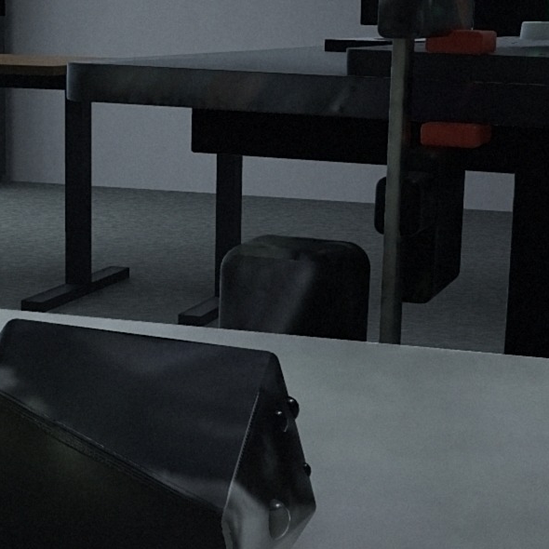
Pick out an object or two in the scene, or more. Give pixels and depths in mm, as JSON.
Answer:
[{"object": "black faceted block", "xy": [193, 494], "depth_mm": 256}]

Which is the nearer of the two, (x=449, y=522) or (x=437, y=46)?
(x=449, y=522)

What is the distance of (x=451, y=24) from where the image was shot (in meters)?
0.65

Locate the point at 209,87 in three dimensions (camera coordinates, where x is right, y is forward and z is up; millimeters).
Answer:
(-31, 707, 90)

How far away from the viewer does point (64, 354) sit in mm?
283

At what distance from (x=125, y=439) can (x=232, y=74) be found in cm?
45.5

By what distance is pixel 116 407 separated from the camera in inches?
10.73

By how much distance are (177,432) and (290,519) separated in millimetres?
29

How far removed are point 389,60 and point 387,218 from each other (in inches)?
3.95

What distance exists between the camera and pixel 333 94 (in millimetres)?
687

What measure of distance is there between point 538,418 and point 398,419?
1.57 inches

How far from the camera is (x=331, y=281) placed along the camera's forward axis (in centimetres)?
62.5

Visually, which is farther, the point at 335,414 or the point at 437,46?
the point at 437,46

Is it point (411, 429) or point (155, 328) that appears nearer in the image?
point (411, 429)

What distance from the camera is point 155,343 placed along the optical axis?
297 mm

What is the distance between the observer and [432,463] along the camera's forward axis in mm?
370

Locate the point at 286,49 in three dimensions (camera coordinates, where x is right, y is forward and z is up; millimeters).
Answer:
(8, 1036, 159)

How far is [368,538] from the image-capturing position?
12.47 inches
